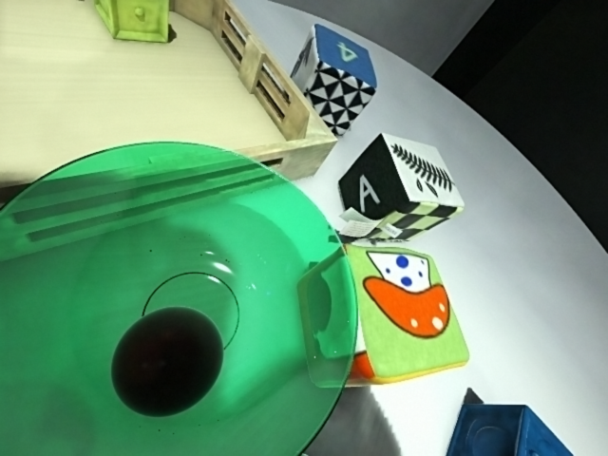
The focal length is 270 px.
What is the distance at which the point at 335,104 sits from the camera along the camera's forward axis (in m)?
0.317

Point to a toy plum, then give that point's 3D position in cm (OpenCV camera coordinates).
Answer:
[158,373], at (-6.4, 6.4, 11.9)

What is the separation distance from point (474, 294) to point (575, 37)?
0.895 m

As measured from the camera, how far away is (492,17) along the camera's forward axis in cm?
79.0

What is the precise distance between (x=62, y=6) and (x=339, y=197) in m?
0.334

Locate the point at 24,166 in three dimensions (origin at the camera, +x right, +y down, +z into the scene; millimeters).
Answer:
(-187, -41, 181)

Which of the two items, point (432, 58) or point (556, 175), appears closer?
point (556, 175)

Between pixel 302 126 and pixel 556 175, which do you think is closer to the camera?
pixel 302 126

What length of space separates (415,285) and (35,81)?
32.3 cm

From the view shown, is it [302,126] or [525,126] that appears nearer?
[302,126]

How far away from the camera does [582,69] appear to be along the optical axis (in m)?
0.712

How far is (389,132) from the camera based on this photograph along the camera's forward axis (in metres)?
0.425

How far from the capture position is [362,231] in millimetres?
233

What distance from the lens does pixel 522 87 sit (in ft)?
2.751

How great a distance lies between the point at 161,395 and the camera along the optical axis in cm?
11.9

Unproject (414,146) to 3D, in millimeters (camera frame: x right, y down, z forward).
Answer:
(106, -78, 260)

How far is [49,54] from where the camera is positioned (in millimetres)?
233

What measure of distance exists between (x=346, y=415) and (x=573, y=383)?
0.306 meters
